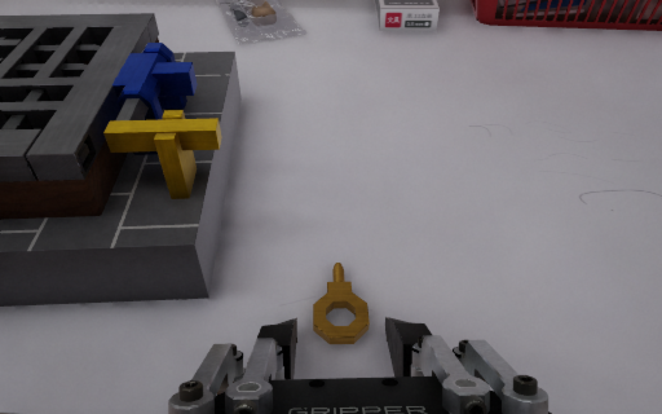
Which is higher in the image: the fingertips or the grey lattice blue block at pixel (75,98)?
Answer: the grey lattice blue block at pixel (75,98)
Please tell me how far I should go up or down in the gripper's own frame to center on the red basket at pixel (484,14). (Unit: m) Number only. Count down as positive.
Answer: -0.22
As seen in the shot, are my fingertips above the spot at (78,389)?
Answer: yes
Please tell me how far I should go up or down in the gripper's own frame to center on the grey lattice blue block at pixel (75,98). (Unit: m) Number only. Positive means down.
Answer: -0.10
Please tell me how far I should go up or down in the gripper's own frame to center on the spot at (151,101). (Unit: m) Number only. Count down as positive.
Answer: -0.10
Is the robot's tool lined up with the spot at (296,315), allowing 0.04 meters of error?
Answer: yes
